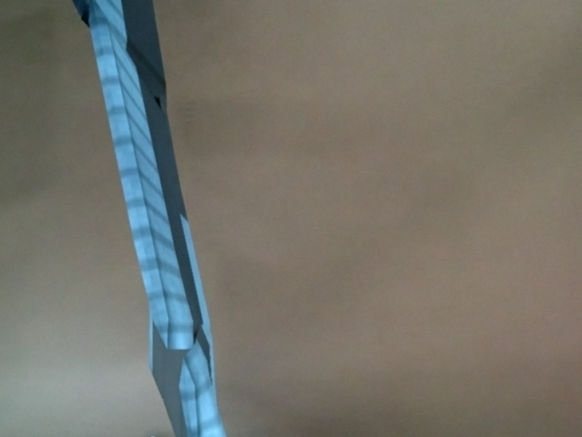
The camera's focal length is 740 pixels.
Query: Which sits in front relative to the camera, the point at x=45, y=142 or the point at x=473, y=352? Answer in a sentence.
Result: It's the point at x=45, y=142.
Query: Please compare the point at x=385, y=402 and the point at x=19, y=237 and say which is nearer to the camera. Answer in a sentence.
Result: The point at x=19, y=237 is in front.
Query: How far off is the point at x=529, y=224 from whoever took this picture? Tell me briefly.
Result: 66.2 centimetres, roughly.
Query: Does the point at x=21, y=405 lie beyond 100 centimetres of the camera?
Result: No
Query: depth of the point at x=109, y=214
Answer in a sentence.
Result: I'd say 58.6 centimetres.
